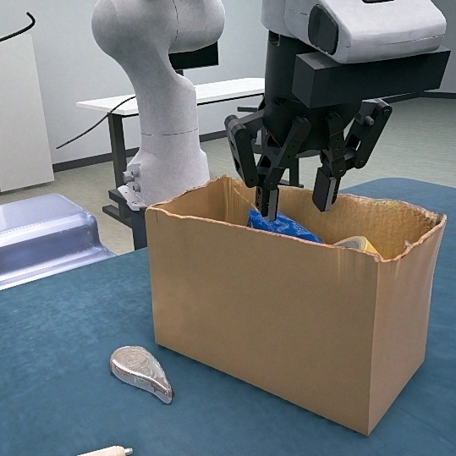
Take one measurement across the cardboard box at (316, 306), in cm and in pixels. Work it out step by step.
Real size ≈ 25.6 cm
Endpoints: (150, 279), (428, 325)
Size in pixels = √((428 - 150)² + (325 - 279)²) = 282 px
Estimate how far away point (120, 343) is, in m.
0.549
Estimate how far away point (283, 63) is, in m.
0.354
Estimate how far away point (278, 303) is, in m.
0.412
